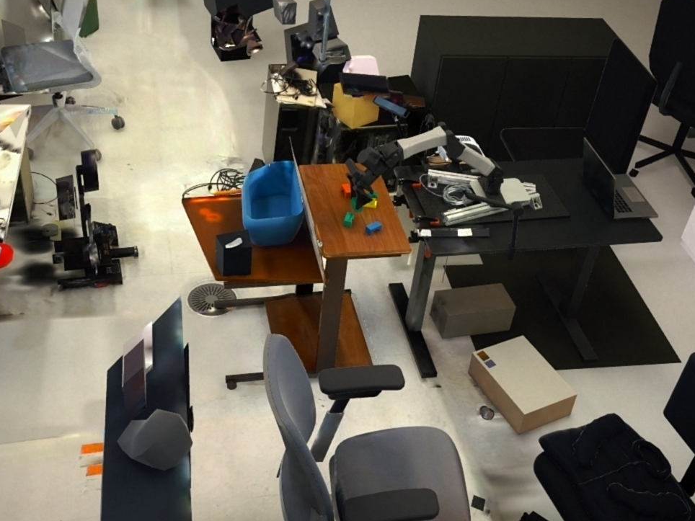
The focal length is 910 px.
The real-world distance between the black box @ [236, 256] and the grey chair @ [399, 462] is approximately 1.02 metres.
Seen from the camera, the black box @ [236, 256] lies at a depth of 3.41 metres.
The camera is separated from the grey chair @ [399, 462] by 2.90 metres.
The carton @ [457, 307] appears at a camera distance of 4.15 metres.
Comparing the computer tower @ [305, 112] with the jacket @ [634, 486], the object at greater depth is the computer tower.
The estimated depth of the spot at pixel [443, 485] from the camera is 2.87 metres.
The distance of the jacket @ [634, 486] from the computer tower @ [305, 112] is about 2.55 metres.
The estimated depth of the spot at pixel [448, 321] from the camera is 4.13 metres.
